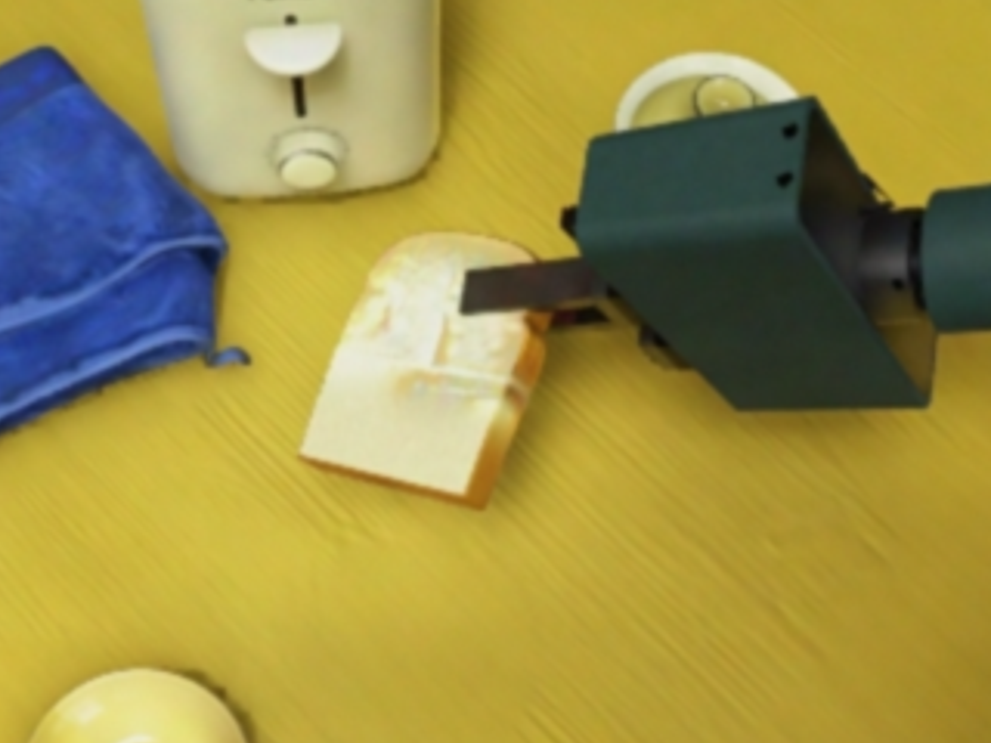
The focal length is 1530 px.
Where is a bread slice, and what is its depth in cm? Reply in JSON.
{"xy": [422, 376], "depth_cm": 58.8}
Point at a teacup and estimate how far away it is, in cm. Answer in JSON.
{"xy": [735, 63], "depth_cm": 70.8}
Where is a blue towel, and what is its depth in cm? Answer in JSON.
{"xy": [13, 258], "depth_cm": 70.3}
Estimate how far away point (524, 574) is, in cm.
68.0
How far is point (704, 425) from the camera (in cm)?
70.6
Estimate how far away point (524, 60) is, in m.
0.781
